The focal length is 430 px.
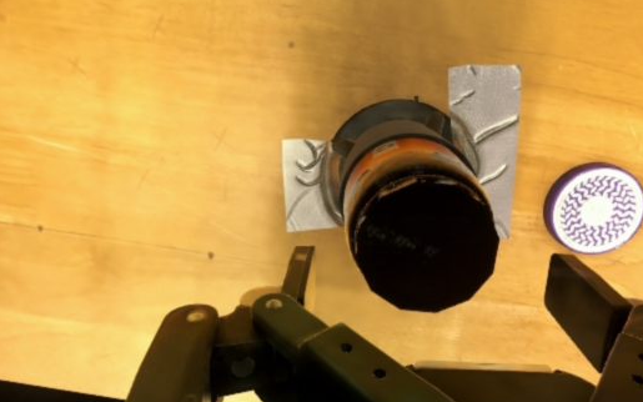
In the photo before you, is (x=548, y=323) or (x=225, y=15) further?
(x=548, y=323)

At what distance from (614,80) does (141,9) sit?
0.321 meters

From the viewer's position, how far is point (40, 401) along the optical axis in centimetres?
68.9

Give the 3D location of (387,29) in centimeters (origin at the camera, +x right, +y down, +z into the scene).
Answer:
(4.4, -11.4, 27.9)

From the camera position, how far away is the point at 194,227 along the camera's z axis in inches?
13.11

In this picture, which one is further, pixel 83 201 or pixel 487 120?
pixel 83 201

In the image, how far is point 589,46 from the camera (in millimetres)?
272

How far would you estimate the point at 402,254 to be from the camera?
0.189 m

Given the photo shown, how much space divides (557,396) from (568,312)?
0.065 meters

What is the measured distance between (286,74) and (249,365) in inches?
8.73

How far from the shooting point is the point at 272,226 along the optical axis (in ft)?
1.074

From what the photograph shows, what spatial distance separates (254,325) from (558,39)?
0.273m

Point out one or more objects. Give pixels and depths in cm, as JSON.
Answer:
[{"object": "jar", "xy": [413, 189], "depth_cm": 18.0}]

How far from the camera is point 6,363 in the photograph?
0.385 metres

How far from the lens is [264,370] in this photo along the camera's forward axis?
0.112 meters

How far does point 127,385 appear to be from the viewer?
382 millimetres

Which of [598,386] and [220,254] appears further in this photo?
[220,254]

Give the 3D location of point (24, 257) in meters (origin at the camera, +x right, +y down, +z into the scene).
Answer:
(-0.237, 0.045, 0.353)
